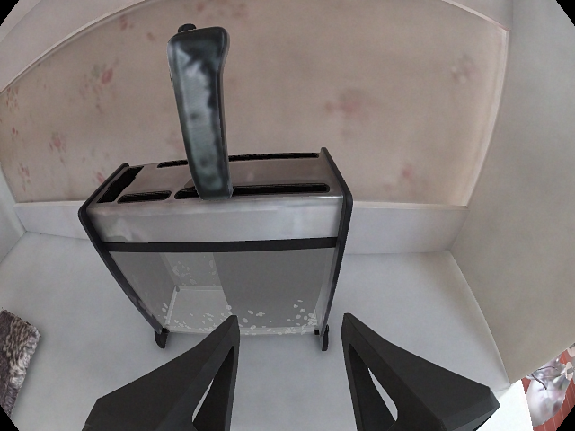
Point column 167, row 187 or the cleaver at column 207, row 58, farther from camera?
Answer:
Given point column 167, row 187 and the cleaver at column 207, row 58, the farther one from the lens is point column 167, row 187.
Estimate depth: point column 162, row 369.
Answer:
From the viewpoint of this photo, point column 162, row 369 is 5.0 cm away.
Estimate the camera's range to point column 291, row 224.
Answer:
In this image, the depth of point column 291, row 224 is roughly 15.8 cm.
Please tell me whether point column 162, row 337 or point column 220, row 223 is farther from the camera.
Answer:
Of point column 162, row 337 and point column 220, row 223, the one sitting further away is point column 162, row 337.
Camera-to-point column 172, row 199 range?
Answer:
The camera is separated from point column 172, row 199 by 14.4 cm.
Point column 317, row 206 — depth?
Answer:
The z-distance from the camera to point column 317, row 206 is 15.0 cm.
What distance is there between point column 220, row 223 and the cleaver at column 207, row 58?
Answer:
The distance from point column 220, row 223 to the cleaver at column 207, row 58 is 10.1 cm.
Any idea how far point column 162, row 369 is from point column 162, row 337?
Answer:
The straight-line distance between point column 162, row 369 and point column 162, row 337 is 25.7 cm.
